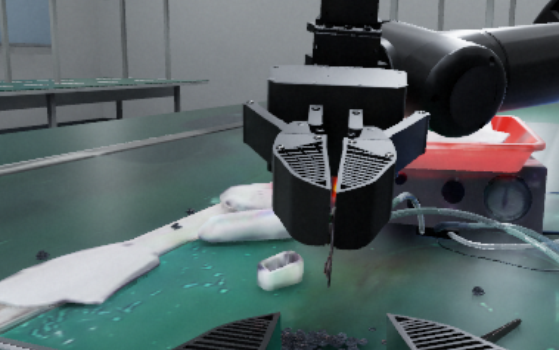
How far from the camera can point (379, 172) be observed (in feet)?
0.740

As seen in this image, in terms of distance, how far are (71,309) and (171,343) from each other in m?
0.099

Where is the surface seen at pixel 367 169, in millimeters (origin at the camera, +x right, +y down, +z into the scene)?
(35, -2, 228)

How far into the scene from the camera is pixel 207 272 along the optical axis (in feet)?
1.653

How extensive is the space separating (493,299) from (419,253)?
0.372 feet

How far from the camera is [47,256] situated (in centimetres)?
54.7

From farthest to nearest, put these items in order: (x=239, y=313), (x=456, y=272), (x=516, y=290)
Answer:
(x=456, y=272) > (x=516, y=290) > (x=239, y=313)

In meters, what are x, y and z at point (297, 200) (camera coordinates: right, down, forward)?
(0.007, 0.010, 0.221)

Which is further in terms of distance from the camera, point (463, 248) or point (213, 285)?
point (463, 248)

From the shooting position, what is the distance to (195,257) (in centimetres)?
54.1

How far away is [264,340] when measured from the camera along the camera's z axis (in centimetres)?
13.2

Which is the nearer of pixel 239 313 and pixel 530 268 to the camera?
pixel 239 313

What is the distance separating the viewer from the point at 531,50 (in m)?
0.472

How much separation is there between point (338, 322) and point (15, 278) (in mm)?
264

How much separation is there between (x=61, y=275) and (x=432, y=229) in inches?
14.10

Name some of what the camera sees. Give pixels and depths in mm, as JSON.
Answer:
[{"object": "white folded cloth", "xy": [81, 279], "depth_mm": 468}, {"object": "dark grey tweezers", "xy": [500, 334], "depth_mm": 374}, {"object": "hollow rounded rectangular ring", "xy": [276, 268], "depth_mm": 479}, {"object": "white rounded cylinder", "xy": [254, 228], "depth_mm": 577}]

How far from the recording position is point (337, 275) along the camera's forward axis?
1.620 ft

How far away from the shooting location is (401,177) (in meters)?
0.623
